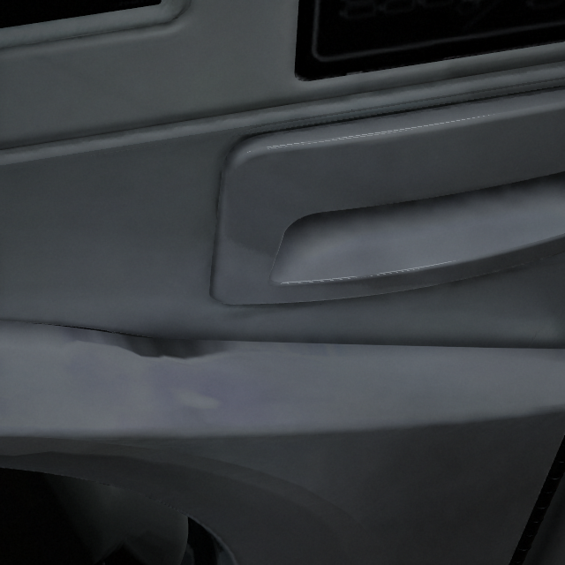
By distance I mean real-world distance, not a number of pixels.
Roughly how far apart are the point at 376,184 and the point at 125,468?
13.0 cm

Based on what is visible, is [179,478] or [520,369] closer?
[179,478]

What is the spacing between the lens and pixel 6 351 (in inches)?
26.53

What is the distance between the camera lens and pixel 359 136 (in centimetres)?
63.0

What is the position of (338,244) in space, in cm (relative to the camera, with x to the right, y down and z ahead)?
(1.8, -1.2, 69.7)

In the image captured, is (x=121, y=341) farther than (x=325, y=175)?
Yes

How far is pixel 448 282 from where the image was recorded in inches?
28.09

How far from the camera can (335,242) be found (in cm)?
69.6

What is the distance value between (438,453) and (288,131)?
0.577 feet

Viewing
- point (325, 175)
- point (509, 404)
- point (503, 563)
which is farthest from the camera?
point (503, 563)

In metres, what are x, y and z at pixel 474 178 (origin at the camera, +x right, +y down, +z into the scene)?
(0.057, -0.031, 0.661)

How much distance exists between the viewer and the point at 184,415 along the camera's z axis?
0.695 meters

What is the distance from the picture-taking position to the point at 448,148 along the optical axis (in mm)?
644

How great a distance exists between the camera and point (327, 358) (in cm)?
73.4

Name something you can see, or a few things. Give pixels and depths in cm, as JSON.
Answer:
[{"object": "detergent dispenser drawer", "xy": [320, 183], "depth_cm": 64.4}]

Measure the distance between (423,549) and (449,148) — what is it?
0.758 ft

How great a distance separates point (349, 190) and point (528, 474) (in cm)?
20.2

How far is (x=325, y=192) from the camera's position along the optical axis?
649 millimetres
